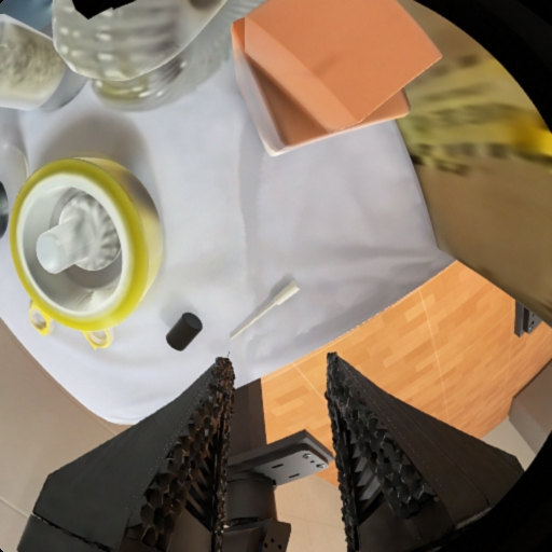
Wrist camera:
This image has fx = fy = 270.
I'd like to know the width of the black cap at pixel (176, 334).

0.7 in.

If I drew a straight line from the black cap at pixel (176, 334) to the yellow ring handle at pixel (36, 326), how long would it be?

6.0 in.

